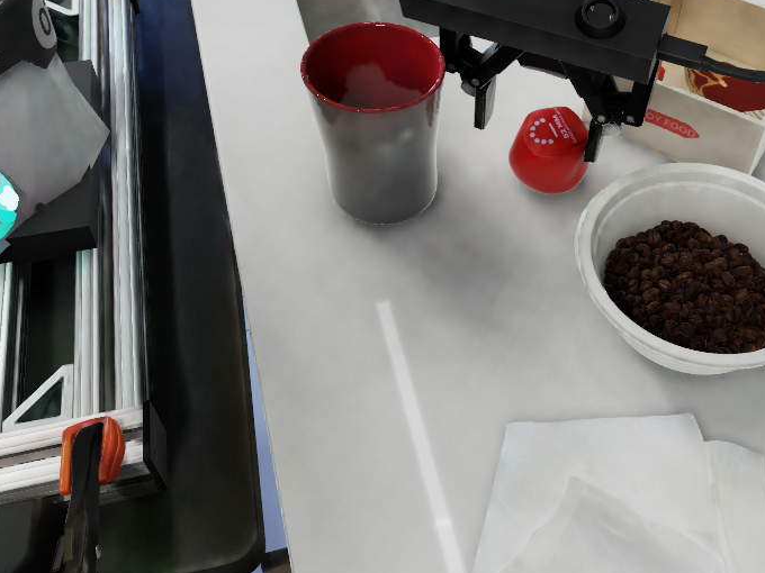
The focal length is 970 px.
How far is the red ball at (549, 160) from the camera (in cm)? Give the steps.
Real size ≈ 6.0 cm
Edge pixels: (549, 107), (549, 194)
Size in the image = 194 - 107 = 87 px
Distance from the camera = focal length * real size / size in the image = 970 * 6.0 / 87 = 66.9 cm
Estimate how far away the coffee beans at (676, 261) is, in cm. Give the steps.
Real size ≈ 3.9 cm
Edge pixels: (653, 256), (712, 270)
Size in the image = sqrt((712 - 653)^2 + (270 - 256)^2) = 61 px
Distance from the camera = focal length * real size / size in the image = 970 * 3.9 / 61 = 62.0 cm
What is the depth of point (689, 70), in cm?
76.1
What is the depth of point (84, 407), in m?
0.56
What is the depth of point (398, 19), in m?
1.09
